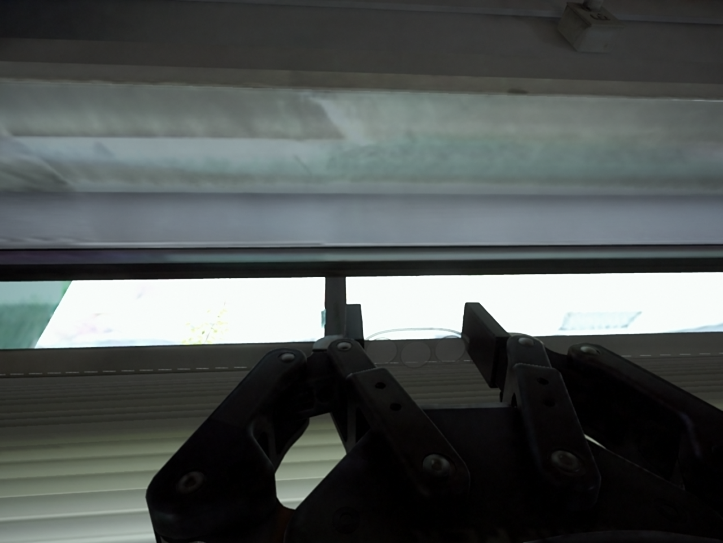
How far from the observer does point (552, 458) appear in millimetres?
71

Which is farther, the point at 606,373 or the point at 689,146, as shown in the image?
the point at 689,146

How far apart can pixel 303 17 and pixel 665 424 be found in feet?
2.650

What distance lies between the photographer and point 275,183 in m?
0.290

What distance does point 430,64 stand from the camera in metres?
0.358

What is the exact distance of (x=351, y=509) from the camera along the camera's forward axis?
6.7 cm

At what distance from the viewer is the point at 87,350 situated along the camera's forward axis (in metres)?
0.160

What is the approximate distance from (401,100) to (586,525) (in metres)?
0.243

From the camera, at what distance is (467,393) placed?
161 mm

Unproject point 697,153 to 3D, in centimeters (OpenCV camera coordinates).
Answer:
(27.2, -9.6, 28.9)

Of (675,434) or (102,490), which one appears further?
(102,490)

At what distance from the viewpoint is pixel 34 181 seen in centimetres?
27.7

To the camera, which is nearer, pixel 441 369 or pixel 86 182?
pixel 441 369

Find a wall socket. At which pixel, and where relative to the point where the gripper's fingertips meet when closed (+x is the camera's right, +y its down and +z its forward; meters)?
(573,21), offset (0.365, -0.481, 0.483)

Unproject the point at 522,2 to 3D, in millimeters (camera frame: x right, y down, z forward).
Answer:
(340, -568, 755)

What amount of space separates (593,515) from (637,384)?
5.0 cm

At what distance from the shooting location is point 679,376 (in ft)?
0.558
